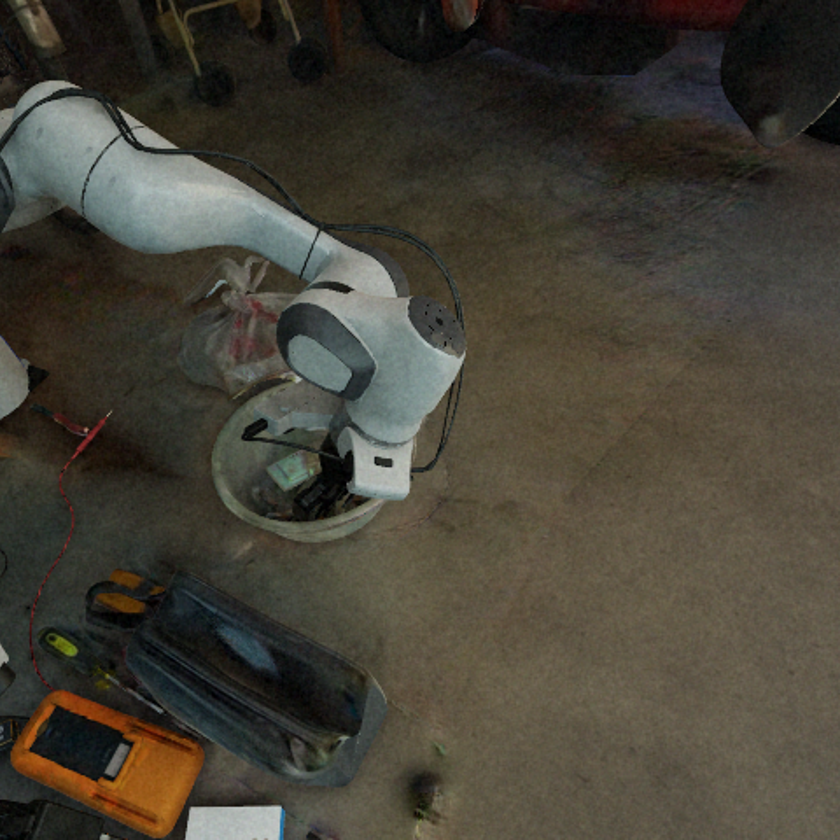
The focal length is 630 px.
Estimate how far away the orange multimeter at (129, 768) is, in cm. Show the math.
Actual size ≈ 18.6 cm
Edge pixels: (29, 719), (187, 796)
Apparent size = √((187 − 29)² + (796 − 719)²) = 176 px
Depth = focal length × actual size / apparent size = 630 × 18.6 / 176 = 66.6 cm
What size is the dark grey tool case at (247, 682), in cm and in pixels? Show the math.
Actual size ≈ 34.9 cm
Edge pixels: (85, 596), (369, 748)
Apparent size = √((369 − 85)² + (748 − 596)²) = 322 px
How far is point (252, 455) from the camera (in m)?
0.909
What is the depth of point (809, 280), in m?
1.111
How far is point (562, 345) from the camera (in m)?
1.053
